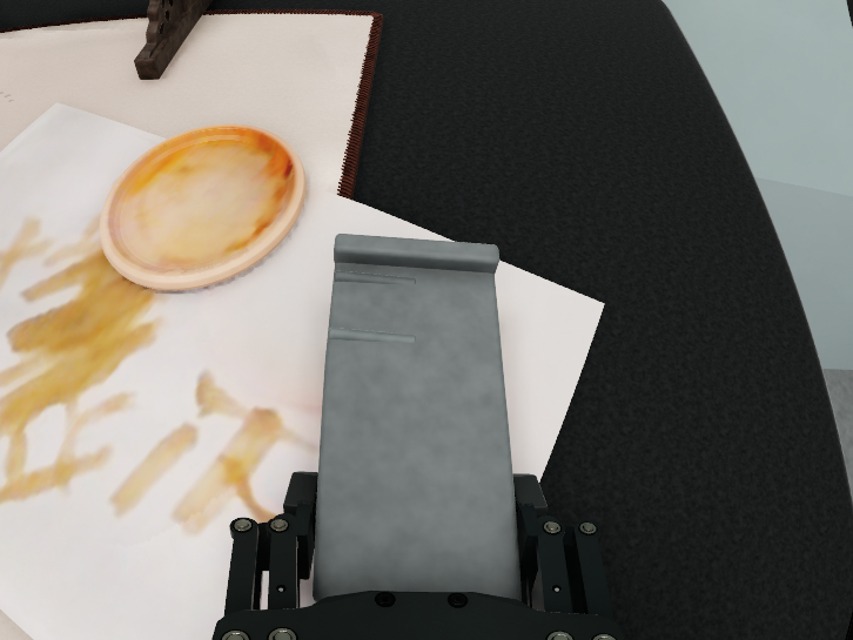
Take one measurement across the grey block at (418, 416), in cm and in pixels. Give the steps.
Actual size ≈ 5.6 cm
Edges: (320, 418), (507, 416)
Size in the image = √((507 - 320)² + (418 - 416)²) = 187 px
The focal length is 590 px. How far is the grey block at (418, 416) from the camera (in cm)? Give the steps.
Distance = focal length × actual size / size in the image = 590 × 5.6 / 187 = 17.7 cm
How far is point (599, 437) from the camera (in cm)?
21.6
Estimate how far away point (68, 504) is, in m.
0.186
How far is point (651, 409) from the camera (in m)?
0.223
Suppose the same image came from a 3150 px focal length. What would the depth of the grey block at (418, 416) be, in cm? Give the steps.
Distance = focal length × actual size / size in the image = 3150 × 5.6 / 187 = 94.3 cm
